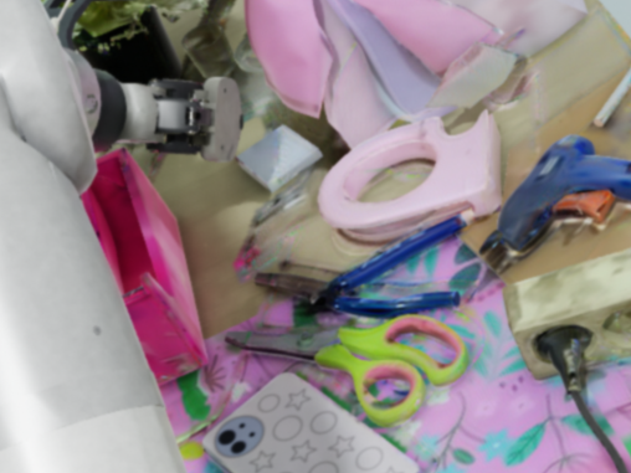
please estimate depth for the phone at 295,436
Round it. about 1.1 meters
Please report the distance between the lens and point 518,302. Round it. about 1.1 meters
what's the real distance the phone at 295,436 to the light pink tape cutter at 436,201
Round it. about 0.2 meters
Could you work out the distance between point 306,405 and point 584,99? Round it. about 0.3 meters
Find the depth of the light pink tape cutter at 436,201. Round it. about 1.2 meters
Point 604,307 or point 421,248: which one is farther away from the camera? point 421,248
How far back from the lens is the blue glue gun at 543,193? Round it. about 1.2 meters
